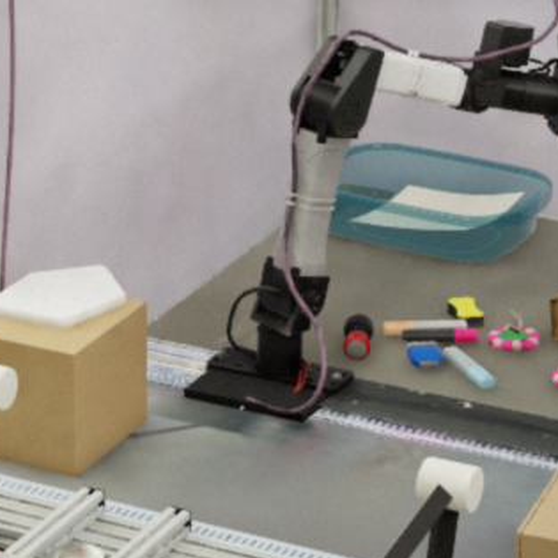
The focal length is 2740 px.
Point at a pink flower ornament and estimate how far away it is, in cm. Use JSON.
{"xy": [502, 335], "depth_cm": 387.0}
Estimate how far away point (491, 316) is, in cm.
397.7
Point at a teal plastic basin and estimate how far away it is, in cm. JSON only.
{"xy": [367, 211], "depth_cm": 420.3}
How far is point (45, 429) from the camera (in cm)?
350.0
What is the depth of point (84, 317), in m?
3.531
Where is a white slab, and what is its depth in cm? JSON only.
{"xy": [93, 287], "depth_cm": 359.8}
